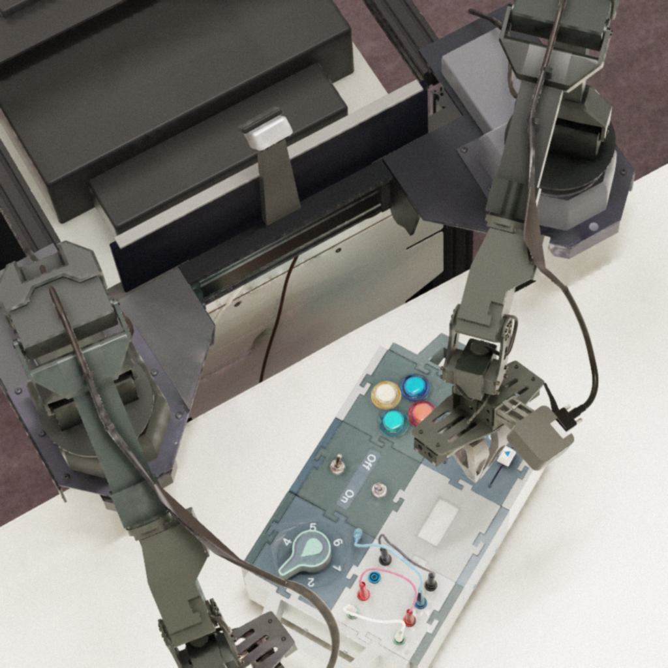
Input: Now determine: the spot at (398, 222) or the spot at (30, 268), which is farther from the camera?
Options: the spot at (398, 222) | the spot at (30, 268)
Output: the spot at (398, 222)
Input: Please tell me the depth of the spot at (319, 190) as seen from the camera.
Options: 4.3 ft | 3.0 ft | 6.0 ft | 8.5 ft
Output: 8.5 ft
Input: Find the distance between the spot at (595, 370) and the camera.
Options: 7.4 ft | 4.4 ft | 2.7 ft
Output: 7.4 ft
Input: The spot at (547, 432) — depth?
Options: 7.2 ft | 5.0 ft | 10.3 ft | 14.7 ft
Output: 7.2 ft
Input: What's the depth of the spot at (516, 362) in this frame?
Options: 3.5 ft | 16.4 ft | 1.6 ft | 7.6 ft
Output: 7.6 ft
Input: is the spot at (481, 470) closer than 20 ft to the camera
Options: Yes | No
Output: Yes
